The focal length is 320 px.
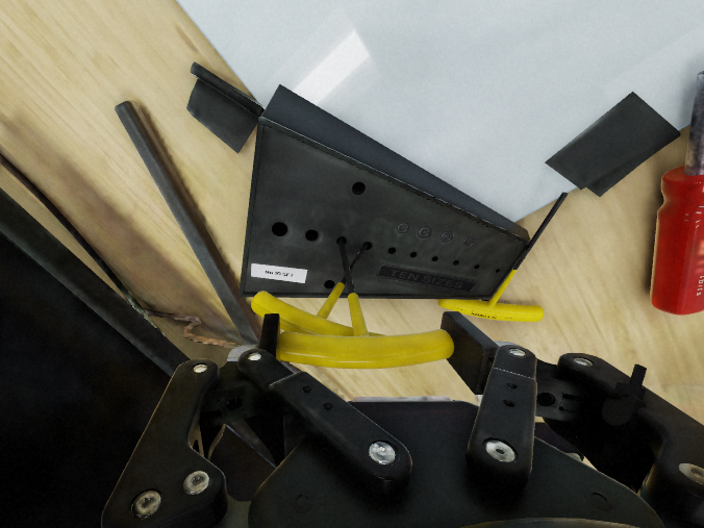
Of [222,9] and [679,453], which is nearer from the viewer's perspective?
[679,453]

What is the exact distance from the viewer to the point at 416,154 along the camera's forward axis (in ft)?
0.789

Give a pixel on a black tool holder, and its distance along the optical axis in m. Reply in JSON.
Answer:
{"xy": [442, 225], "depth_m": 0.238}

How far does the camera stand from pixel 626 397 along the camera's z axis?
10.4 centimetres

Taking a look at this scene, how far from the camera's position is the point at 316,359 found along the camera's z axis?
5.50 inches

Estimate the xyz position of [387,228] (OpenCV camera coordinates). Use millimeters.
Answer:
(18, -22, 233)

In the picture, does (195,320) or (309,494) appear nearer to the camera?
(309,494)

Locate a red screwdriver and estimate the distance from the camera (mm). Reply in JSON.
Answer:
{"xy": [683, 290], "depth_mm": 259}

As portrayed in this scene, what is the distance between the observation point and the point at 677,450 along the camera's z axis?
8.7 centimetres

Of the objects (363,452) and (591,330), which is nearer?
(363,452)

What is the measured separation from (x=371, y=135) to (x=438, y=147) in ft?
0.149

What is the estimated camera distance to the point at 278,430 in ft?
0.300

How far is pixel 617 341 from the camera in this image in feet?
1.036

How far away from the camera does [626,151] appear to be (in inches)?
9.47

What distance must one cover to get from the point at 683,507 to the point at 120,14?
33.3 cm

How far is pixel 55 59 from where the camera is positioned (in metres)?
0.211

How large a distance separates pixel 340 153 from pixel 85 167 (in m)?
0.224

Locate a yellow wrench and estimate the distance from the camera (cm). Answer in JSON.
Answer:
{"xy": [437, 342], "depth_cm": 15.2}

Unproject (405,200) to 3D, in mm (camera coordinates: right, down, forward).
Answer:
(28, -39, 224)

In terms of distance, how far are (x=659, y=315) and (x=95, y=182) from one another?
476 mm
